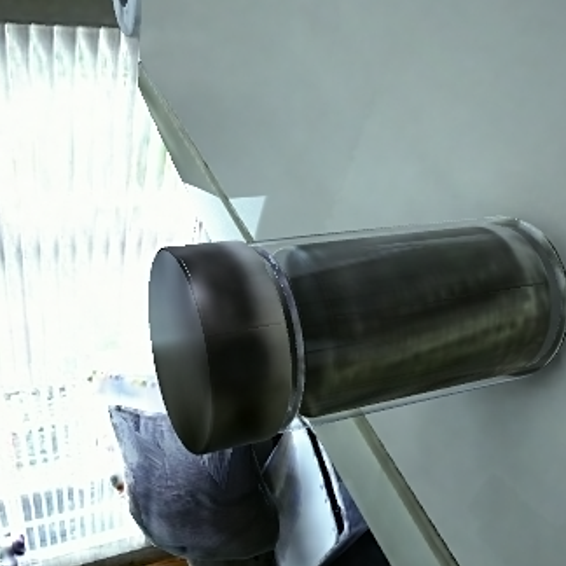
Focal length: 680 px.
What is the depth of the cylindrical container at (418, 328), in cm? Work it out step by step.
Actual size ~ 4.0 cm
Opposite edges: (401, 225), (430, 399)
Size in pixels = sqrt((430 - 401)**2 + (399 - 225)**2) = 176 px
Depth = focal length * actual size / size in pixels = 680 * 4.0 / 176 = 15.5 cm
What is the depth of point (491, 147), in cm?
17.8
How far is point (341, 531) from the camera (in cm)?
177.2
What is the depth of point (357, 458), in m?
0.269
